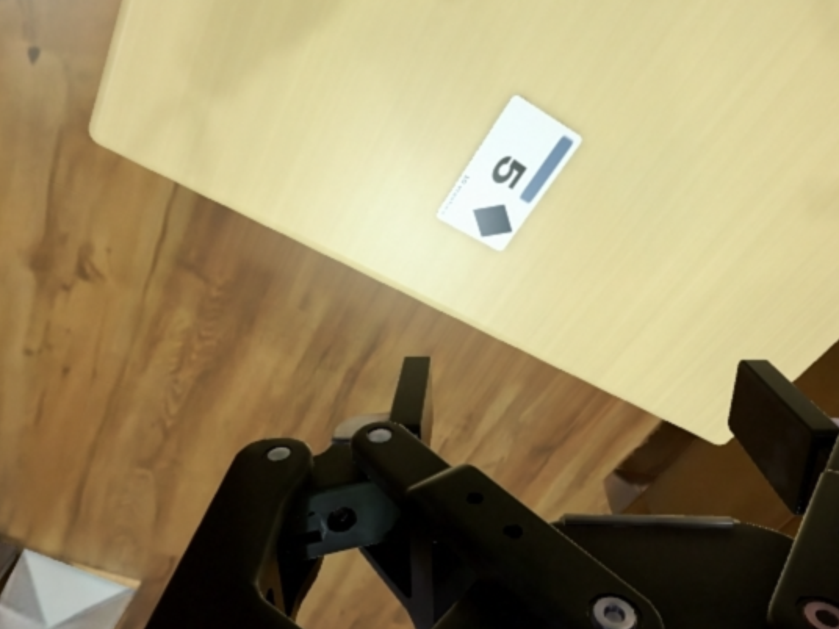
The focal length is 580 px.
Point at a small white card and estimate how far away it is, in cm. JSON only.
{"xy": [506, 177], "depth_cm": 34.5}
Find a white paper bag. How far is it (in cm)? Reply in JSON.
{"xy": [32, 620], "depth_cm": 110.5}
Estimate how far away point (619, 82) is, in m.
0.321
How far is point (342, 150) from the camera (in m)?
0.336
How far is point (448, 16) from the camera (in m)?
0.302
